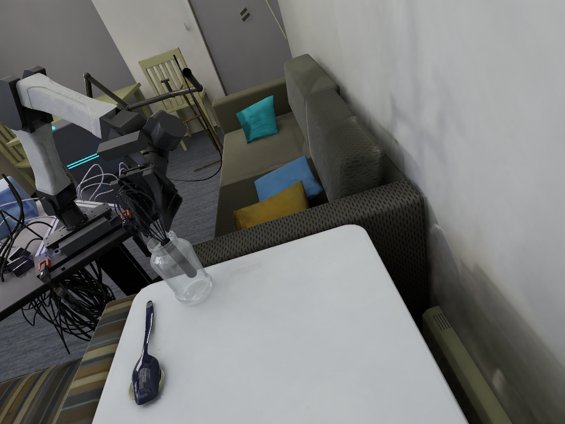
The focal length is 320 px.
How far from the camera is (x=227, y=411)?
1.710ft

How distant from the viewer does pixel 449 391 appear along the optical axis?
17.92 inches

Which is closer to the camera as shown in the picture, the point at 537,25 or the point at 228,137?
the point at 537,25

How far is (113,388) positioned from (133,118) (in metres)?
0.54

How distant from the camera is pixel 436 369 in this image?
0.48 metres

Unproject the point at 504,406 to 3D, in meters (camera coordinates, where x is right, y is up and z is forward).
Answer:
(0.544, -0.477, 0.786)

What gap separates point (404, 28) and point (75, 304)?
1092 millimetres

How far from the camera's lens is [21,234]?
3.831ft

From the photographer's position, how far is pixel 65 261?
3.011ft

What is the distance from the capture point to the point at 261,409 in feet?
1.67

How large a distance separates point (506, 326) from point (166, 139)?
78.4 cm

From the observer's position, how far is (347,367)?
52.0cm

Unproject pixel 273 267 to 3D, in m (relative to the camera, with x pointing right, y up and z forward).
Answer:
(-0.020, -0.129, 0.746)

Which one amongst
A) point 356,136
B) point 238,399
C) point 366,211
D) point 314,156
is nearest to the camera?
point 238,399

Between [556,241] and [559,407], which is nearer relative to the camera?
[556,241]

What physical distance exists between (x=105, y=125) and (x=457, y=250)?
0.84m

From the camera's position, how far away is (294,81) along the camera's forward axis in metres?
1.72
